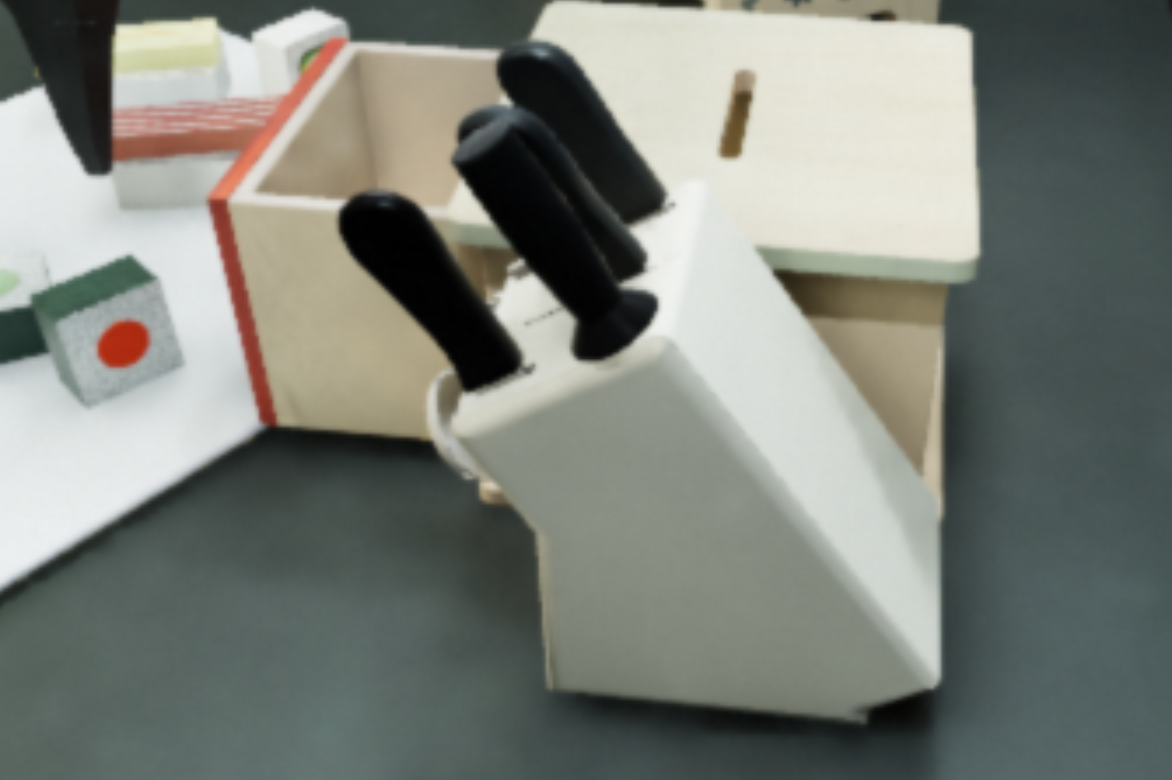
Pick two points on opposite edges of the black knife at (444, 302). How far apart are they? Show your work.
Physical span ≈ 5.7 cm
Edges: (355, 196), (510, 381)
Apparent span = √((510 − 355)² + (381 − 196)²) = 241 px
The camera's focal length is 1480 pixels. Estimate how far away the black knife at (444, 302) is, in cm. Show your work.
Depth = focal length × physical span ÷ apparent span = 1480 × 5.7 ÷ 241 = 35.0 cm
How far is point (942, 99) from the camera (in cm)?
47.9
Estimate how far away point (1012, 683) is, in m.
0.43
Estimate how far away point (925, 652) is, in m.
0.40
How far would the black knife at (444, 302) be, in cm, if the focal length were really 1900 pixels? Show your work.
Depth = focal length × physical span ÷ apparent span = 1900 × 5.7 ÷ 241 = 44.9 cm
